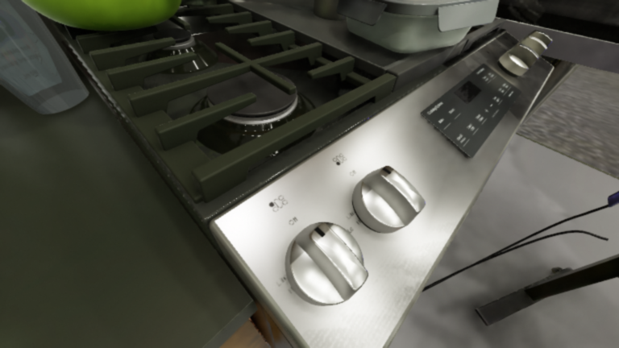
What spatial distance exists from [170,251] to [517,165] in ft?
7.10

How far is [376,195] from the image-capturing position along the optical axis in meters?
0.17

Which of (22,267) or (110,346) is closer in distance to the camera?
(110,346)

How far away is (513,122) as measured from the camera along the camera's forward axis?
1.082 ft

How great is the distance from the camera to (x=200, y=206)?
157 mm

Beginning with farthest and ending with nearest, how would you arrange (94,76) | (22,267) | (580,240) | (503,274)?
(580,240) > (503,274) > (94,76) > (22,267)

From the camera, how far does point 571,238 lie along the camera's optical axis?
1257 millimetres

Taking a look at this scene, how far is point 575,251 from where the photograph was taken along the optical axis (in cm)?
120.2

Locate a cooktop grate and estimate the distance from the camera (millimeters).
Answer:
(164, 131), 172 millimeters

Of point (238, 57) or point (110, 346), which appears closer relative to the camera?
point (110, 346)

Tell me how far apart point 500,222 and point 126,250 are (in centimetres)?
167.7

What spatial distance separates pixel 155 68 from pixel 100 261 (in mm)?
199

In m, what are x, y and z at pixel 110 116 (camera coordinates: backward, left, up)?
(-0.339, 0.299, 0.087)

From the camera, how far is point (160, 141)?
176 mm

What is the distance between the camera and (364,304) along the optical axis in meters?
0.15

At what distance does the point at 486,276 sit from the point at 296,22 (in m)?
1.34

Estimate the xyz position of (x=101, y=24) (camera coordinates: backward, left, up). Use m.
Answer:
(-0.262, 0.241, 0.174)

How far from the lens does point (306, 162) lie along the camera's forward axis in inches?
7.56

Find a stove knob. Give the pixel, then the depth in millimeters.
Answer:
(317, 262), 131 millimeters
